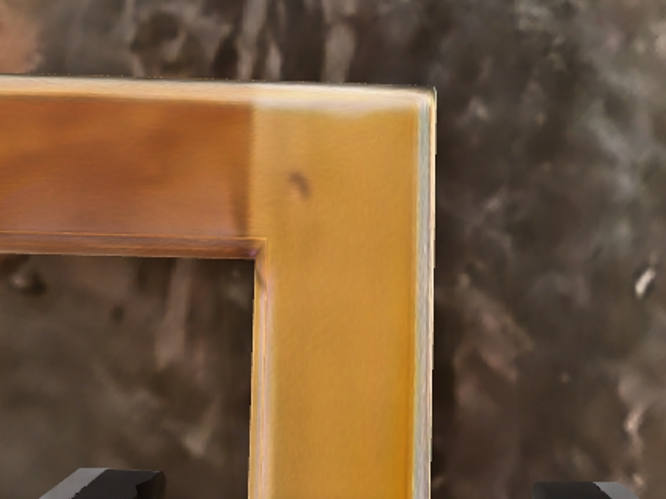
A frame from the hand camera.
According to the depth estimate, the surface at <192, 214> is 0.10 metres from the camera.
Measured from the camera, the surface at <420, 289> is 0.09 metres away.
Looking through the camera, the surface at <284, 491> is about 0.09 metres away.
